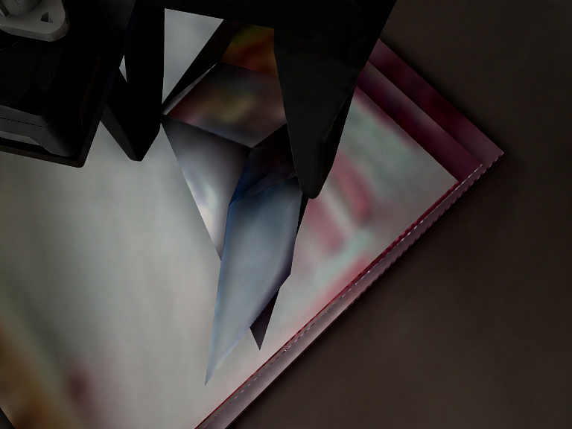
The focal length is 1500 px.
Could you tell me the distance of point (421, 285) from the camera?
1.399 feet

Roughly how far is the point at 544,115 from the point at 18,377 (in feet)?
0.559

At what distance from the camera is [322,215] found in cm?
42.5

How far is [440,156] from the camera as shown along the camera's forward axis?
1.383 feet

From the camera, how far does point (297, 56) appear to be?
317 mm

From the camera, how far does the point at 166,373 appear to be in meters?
0.432

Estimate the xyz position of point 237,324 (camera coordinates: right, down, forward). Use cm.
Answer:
(-1.2, 2.8, 38.7)

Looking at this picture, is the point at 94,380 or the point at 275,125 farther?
the point at 94,380

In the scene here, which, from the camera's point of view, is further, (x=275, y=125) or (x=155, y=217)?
(x=155, y=217)

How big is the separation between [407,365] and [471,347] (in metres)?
0.019

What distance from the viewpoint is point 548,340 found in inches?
16.41

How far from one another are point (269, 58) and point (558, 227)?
96mm

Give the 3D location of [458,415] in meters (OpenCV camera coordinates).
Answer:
(0.048, 0.056, 0.421)

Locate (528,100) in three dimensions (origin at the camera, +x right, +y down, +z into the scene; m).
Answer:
(0.068, -0.032, 0.423)

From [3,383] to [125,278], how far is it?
0.159 feet

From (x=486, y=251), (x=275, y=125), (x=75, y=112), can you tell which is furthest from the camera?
(x=486, y=251)

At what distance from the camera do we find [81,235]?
17.38 inches

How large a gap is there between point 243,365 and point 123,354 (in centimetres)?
3.6

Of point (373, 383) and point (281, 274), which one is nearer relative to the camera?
point (281, 274)

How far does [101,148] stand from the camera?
0.442m

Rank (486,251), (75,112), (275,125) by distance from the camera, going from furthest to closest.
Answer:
1. (486,251)
2. (275,125)
3. (75,112)

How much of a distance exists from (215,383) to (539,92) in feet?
0.403

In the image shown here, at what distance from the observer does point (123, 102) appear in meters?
0.375
